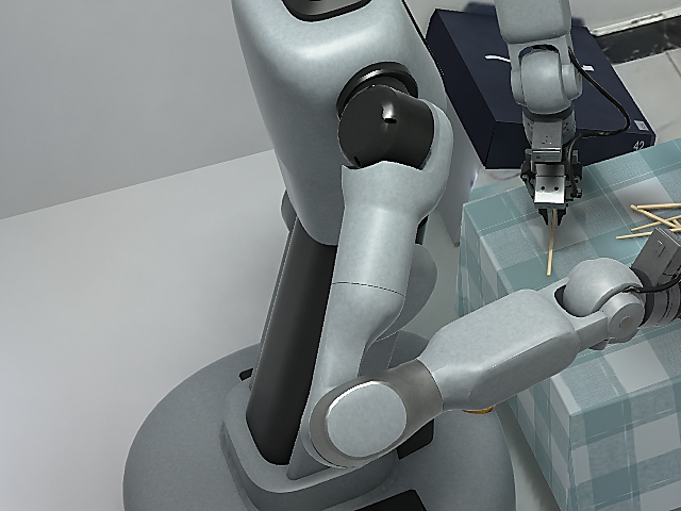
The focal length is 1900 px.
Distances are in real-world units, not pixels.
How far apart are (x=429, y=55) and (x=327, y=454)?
1.843ft

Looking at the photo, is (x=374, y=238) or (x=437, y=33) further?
(x=437, y=33)

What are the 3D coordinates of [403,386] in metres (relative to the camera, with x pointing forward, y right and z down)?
(2.153, 0.072, 0.149)

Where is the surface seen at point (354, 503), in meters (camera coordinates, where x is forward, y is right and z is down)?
(2.857, 0.022, 0.373)

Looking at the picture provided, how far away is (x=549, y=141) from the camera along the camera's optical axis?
8.930 feet

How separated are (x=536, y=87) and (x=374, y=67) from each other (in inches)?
19.51

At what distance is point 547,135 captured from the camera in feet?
8.95

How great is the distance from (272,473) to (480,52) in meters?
1.10

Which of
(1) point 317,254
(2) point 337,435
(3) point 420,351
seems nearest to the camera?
(2) point 337,435

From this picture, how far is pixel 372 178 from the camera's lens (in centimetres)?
218.6

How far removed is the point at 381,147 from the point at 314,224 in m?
0.35

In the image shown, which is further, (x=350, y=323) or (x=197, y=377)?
(x=197, y=377)

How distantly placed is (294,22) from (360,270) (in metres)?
0.33

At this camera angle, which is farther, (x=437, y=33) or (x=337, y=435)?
(x=437, y=33)

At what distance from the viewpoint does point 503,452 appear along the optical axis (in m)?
2.93

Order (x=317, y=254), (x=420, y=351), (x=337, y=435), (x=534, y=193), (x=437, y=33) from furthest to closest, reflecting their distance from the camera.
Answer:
(x=437, y=33), (x=420, y=351), (x=534, y=193), (x=317, y=254), (x=337, y=435)

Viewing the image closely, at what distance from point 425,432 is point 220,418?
32.7 centimetres

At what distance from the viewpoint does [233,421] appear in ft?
9.52

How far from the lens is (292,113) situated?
2.32 meters

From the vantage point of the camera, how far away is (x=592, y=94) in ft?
11.75

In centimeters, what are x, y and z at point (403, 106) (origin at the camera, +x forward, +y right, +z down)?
(219.3, 7.3, -17.2)

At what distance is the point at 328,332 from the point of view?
218.4 cm

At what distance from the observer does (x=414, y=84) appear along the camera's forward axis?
2.29 m
